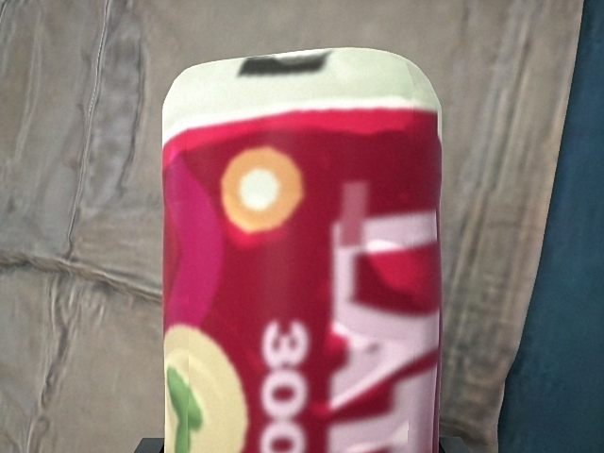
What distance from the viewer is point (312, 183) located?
111 mm

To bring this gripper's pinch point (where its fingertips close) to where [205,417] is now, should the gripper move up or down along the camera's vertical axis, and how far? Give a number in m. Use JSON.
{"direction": "up", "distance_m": 0.024}

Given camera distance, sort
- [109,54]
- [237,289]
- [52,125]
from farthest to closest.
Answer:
[52,125], [109,54], [237,289]

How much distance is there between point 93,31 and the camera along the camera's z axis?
16.37 inches

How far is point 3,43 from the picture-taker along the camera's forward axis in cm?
44.6

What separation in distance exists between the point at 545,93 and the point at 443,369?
12.5 centimetres

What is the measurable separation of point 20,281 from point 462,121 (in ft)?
0.904

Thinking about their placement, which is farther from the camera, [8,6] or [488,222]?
[8,6]

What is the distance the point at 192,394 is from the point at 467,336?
201 mm

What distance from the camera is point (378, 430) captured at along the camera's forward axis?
4.38 inches

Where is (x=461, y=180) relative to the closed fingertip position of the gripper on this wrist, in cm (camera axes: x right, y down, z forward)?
(7.0, -7.5, 15.8)

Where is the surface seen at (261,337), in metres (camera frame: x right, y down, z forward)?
(-0.006, 0.018, 0.110)

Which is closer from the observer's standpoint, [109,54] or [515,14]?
[515,14]

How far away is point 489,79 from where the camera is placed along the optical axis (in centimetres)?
30.2

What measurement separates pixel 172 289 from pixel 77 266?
280 millimetres

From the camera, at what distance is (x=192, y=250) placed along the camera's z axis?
118mm

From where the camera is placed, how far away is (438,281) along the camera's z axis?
125mm

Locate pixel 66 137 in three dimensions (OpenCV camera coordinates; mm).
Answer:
(-143, -54, 418)

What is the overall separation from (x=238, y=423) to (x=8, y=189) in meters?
0.371

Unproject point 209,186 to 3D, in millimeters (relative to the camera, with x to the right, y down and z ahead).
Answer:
(-16, -7, 116)

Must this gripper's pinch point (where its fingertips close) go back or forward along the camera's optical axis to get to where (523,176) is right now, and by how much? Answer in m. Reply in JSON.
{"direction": "forward", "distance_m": 0.147}

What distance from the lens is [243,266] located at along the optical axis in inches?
4.41

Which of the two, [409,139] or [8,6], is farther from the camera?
[8,6]

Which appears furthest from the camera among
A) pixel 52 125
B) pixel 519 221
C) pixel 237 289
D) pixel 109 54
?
pixel 52 125

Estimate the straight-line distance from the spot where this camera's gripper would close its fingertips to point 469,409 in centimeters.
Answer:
15.8

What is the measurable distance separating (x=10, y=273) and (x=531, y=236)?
0.995 feet

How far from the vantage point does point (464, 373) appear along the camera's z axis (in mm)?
290
